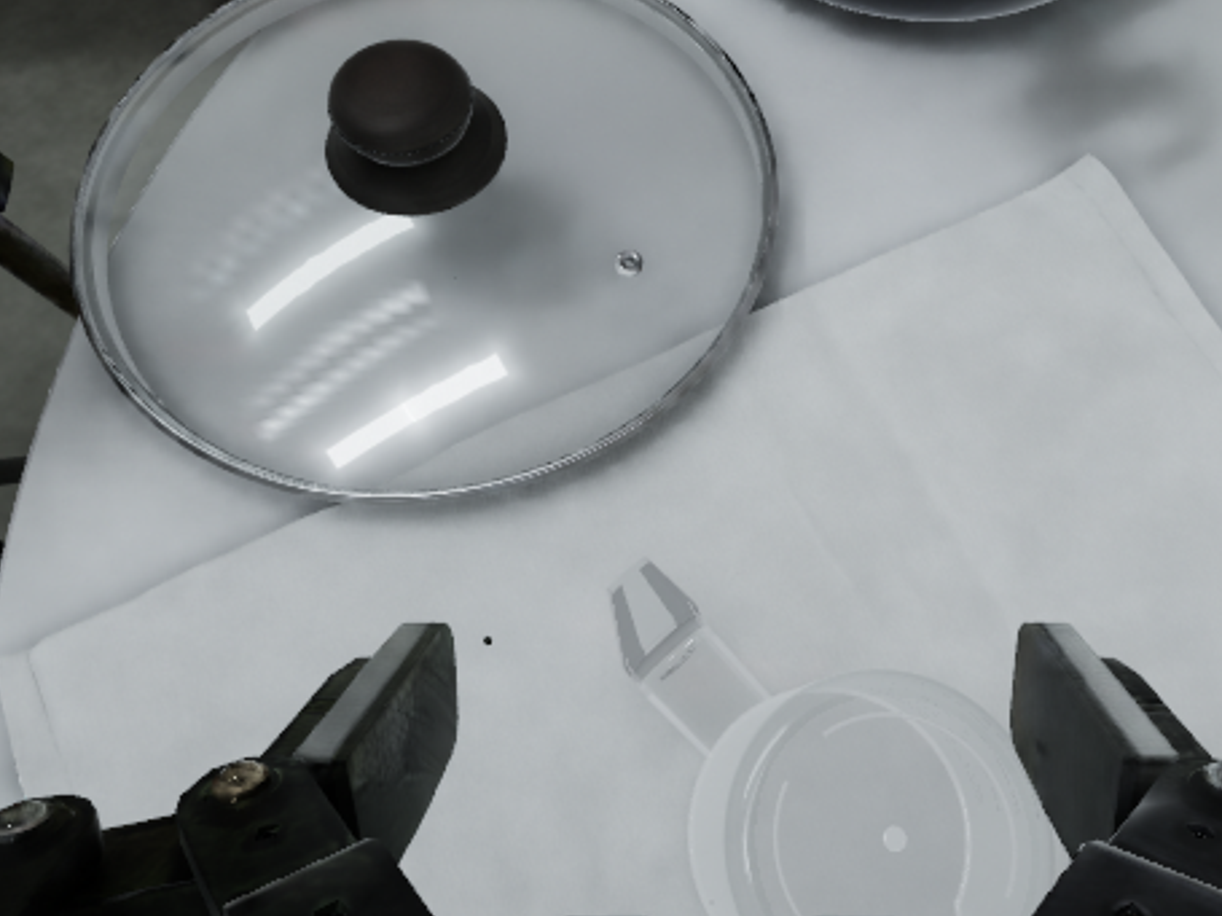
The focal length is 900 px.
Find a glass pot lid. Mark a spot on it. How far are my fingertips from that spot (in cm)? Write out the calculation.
Where the fingertips would meet: at (735, 637), depth ≈ 15.1 cm
Glass pot lid: at (331, 132), depth ≈ 30.3 cm
Forward = object depth - fingertip depth = 30.3 - 15.1 = 15.2 cm
Right of the fingertips ≈ -13.6 cm
Down from the fingertips ≈ -14.3 cm
Total distance = √(forward² + right² + down²) = √(15.2² + (-13.6)² + (-14.3)²) = 24.9 cm
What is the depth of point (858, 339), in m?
0.320
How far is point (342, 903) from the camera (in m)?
0.071
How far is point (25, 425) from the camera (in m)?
1.081
